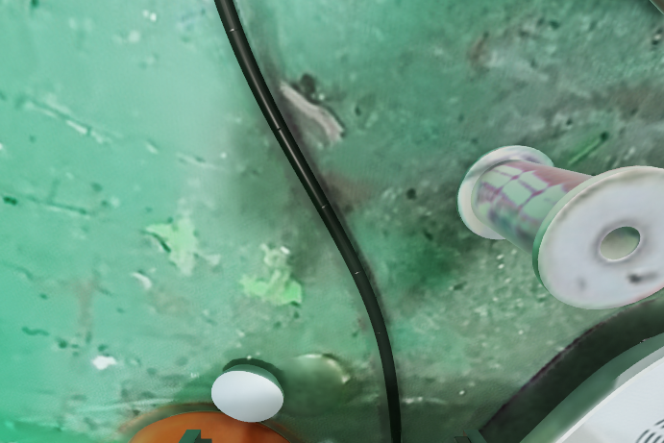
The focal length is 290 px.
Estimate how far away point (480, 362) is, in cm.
16.0
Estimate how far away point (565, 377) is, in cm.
16.1
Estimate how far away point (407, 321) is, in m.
0.152
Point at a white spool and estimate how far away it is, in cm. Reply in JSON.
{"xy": [612, 228], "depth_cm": 7.4}
